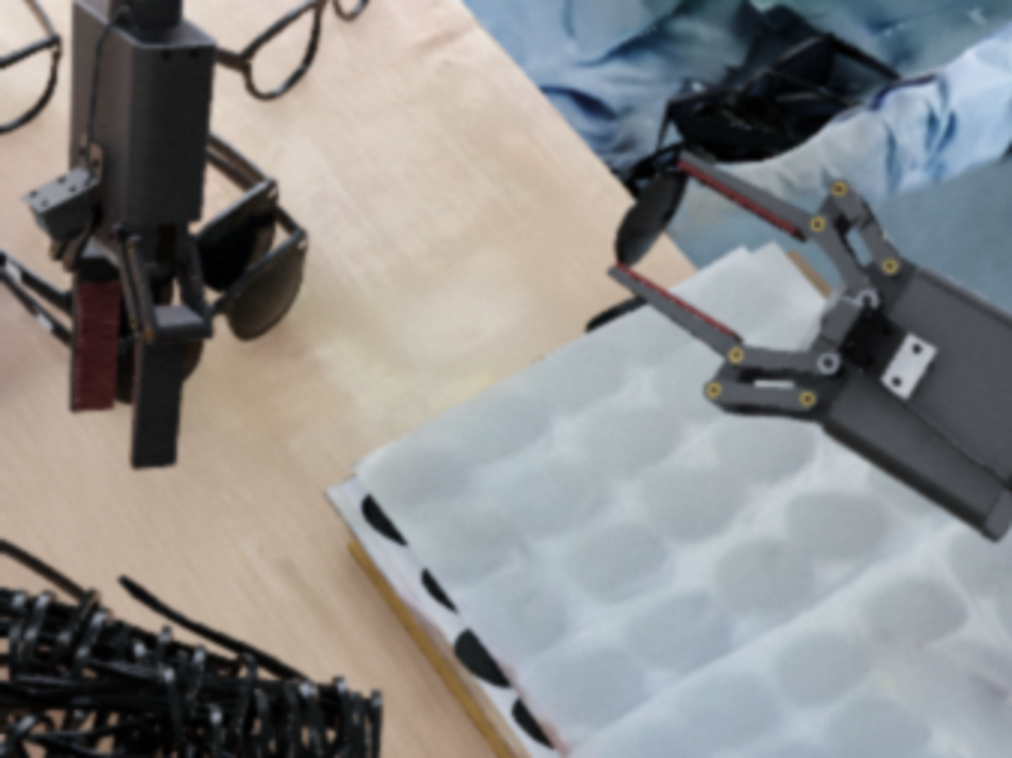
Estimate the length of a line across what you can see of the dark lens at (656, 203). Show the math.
Physical size ≈ 5.3 cm
Endpoints: (619, 260), (681, 167)
Apparent size = √((681 − 619)² + (260 − 167)²) = 112 px
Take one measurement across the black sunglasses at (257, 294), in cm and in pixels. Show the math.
Physical size ≈ 7.0 cm
Endpoints: (232, 332), (304, 228)
Apparent size = √((304 − 232)² + (332 − 228)²) = 126 px
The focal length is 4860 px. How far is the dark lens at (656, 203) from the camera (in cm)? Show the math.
Depth = focal length × physical size / apparent size = 4860 × 5.3 / 112 = 230.0 cm
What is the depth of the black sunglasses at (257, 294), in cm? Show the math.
Depth = focal length × physical size / apparent size = 4860 × 7.0 / 126 = 270.0 cm
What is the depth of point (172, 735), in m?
2.484
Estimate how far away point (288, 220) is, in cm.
268.9
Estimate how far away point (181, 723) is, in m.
2.425
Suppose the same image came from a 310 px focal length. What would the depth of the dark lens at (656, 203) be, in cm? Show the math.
Depth = focal length × physical size / apparent size = 310 × 5.3 / 112 = 14.7 cm
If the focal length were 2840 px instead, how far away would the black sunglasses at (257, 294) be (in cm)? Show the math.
Depth = focal length × physical size / apparent size = 2840 × 7.0 / 126 = 157.8 cm
